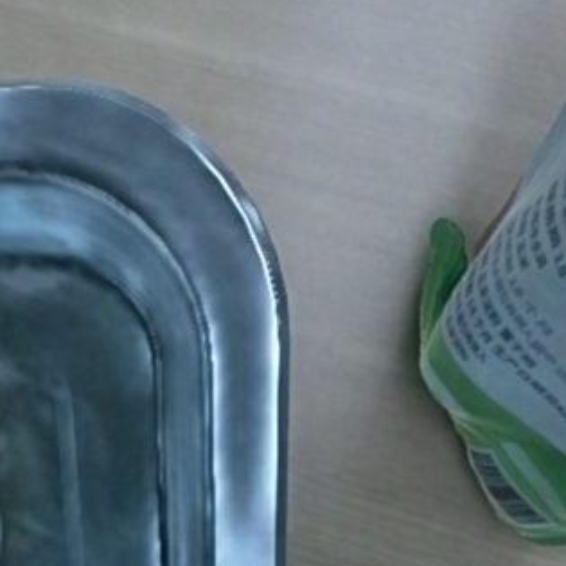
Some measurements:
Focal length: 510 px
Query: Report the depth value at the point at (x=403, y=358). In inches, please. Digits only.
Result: 8.2
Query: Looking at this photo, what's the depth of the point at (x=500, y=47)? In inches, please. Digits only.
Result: 8.1
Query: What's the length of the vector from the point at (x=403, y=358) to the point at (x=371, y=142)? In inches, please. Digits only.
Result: 3.2
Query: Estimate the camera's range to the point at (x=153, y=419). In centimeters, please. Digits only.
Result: 8.3
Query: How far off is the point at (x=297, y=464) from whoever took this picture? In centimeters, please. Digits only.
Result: 20.9
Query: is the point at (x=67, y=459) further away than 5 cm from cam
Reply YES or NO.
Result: YES
